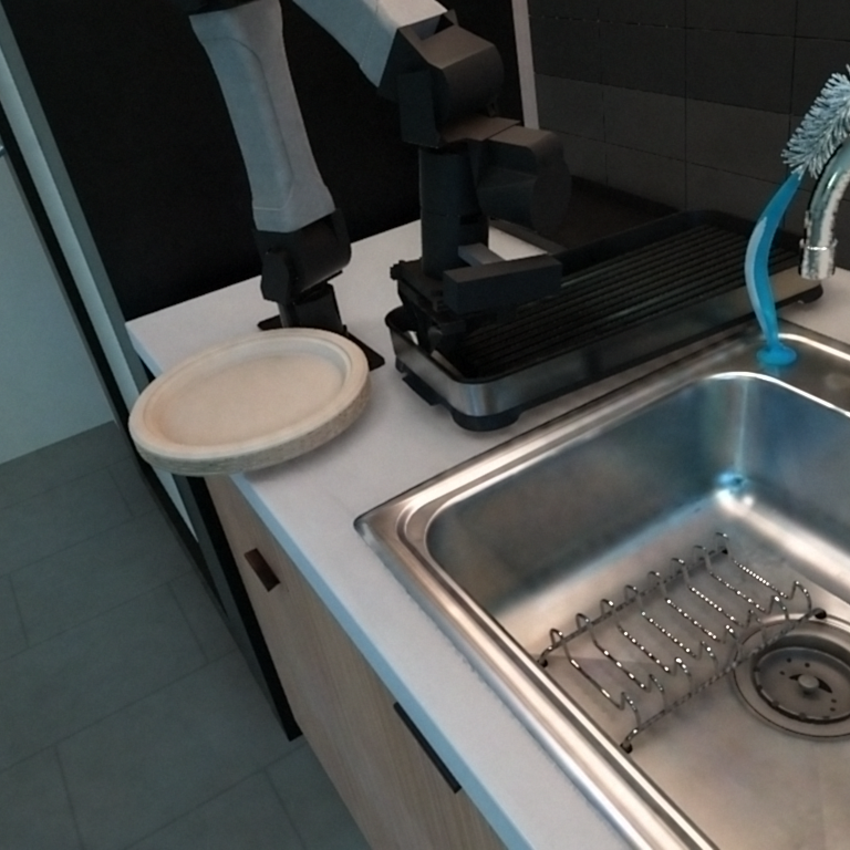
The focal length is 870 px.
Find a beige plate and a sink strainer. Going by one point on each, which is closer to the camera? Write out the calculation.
Beige plate: pixel (236, 414), depth ≈ 80.4 cm
Sink strainer: pixel (793, 674), depth ≈ 69.0 cm
Compare the depths: 69.0 < 80.4
Answer: sink strainer
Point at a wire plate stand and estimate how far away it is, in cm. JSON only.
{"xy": [625, 747], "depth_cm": 62.0}
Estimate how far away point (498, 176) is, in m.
0.651
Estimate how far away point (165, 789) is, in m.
1.519
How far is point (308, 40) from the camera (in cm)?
109.6
